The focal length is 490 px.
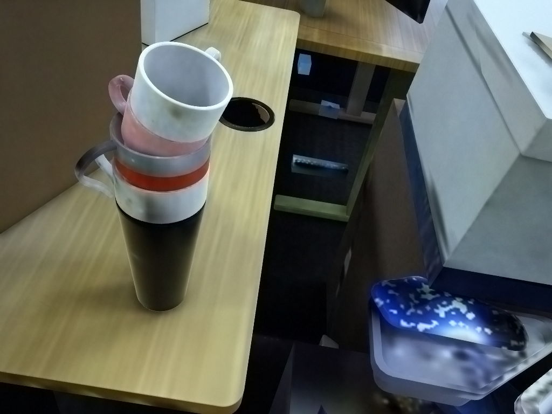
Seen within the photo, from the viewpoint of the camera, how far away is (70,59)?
0.487 metres

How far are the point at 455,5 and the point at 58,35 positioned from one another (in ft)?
2.239

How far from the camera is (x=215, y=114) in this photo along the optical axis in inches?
12.54

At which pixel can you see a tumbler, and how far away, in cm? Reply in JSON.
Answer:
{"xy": [154, 286], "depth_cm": 44.2}

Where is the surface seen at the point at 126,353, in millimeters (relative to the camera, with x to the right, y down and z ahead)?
(-134, 132, 441)

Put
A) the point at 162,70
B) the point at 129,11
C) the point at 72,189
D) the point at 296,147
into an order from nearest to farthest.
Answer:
the point at 162,70
the point at 129,11
the point at 72,189
the point at 296,147

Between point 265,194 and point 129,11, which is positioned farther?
point 265,194

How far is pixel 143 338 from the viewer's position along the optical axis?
45.5 cm

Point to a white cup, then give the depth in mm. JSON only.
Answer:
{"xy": [166, 208], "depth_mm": 367}

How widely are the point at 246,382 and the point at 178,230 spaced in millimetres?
1015

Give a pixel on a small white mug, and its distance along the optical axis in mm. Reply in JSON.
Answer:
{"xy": [162, 85], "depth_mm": 353}

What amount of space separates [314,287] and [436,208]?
0.871 metres

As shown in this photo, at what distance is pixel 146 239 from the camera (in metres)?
0.390

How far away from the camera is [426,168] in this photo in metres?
0.827

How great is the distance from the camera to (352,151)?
2.156 meters

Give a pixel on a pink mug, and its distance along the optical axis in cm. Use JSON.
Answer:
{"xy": [154, 142], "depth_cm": 32.7}

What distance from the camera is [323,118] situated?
231.9cm

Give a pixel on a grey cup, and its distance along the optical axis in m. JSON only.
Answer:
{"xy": [151, 164], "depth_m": 0.337}

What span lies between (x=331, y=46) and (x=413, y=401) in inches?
30.41

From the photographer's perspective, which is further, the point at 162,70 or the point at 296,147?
the point at 296,147

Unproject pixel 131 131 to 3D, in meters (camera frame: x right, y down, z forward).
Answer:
(-0.098, -0.051, 0.333)

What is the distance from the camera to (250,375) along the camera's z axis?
1317 mm
